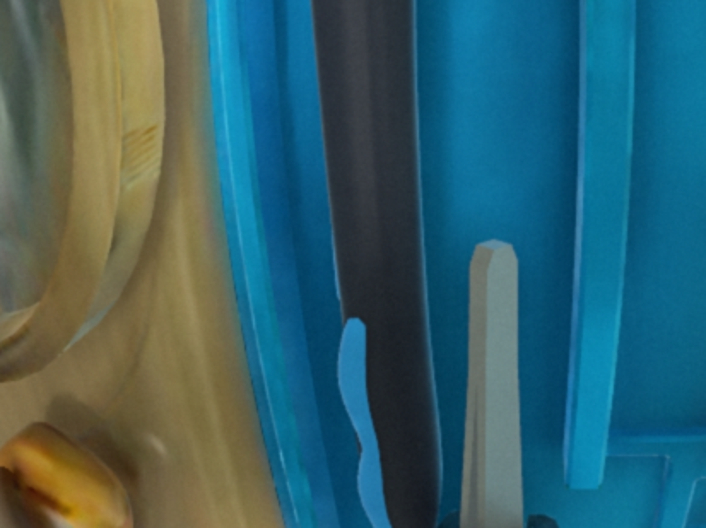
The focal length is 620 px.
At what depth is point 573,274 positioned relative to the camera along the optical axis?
0.079 meters

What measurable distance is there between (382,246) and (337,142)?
0.013m

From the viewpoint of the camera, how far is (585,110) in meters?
0.063

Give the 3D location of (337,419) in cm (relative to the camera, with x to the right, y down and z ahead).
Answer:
(-0.3, 2.5, 9.8)

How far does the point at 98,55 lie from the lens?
76mm

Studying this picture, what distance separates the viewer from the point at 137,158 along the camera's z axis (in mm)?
85

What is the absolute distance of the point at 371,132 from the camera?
65 millimetres

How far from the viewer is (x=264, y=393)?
0.328ft

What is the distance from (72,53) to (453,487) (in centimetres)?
8.8

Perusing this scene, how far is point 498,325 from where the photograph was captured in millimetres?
63

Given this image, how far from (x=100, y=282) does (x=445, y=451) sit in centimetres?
6.0

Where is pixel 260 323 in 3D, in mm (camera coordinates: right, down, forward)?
(-13, 8, 83)

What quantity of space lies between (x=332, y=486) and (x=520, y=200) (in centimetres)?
6.0

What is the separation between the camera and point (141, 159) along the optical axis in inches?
3.37

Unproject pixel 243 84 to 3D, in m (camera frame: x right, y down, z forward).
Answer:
(-0.014, -0.021, 0.072)

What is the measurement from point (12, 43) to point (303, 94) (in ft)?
0.186

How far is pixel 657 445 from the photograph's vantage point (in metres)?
0.082
